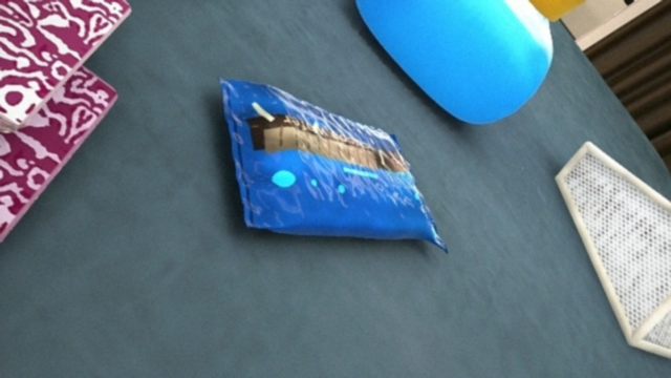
Compare the surface at 643,341 with the surface at 303,131: which one is closer to the camera?
Answer: surface at 303,131
depth of the surface at 95,30
(Unit: meters)
Answer: 0.153
What's the range from the camera to the surface at 296,131 (meters)?
Answer: 0.200
Camera distance of the blue snack packet at 340,186 (meters)?
Answer: 0.203
Tell me: the surface at 397,168 or the surface at 499,79, which is nearer the camera?
Answer: surface at 397,168
